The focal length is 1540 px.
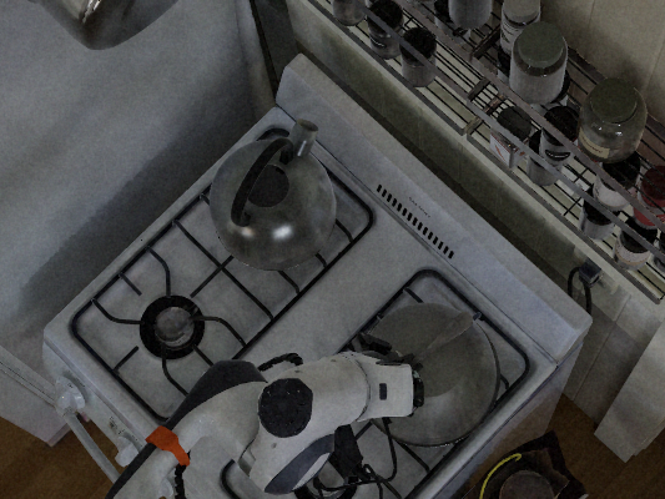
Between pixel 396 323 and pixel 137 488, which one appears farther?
pixel 396 323

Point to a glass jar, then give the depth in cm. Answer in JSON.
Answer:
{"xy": [542, 61], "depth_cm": 153.4}

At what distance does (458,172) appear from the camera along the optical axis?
2440 millimetres

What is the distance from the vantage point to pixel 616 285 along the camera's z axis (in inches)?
87.46

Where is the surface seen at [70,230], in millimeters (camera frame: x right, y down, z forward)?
(-410, -30, 2418)

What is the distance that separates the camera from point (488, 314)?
2.337m

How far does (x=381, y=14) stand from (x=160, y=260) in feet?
2.199

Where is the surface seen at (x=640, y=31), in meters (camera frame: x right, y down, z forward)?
(0.295, -0.208, 1.471)

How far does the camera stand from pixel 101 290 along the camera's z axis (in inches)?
93.71

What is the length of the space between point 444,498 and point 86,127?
2.642 ft

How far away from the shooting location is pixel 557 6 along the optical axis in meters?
1.583

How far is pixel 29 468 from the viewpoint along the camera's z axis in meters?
3.258

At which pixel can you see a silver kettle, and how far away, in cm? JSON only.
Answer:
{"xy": [277, 176], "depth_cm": 238.1}

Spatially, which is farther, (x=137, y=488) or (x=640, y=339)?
(x=640, y=339)

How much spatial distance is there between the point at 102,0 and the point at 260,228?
821 millimetres

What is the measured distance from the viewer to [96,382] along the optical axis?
2.346 meters

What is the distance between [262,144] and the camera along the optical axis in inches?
89.93

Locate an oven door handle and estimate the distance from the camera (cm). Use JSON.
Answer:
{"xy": [110, 469], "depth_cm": 246.9}

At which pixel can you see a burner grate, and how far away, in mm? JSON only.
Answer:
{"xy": [172, 223], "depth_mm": 2390}

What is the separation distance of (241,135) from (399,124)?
0.368 m

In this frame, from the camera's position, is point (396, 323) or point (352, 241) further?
point (352, 241)
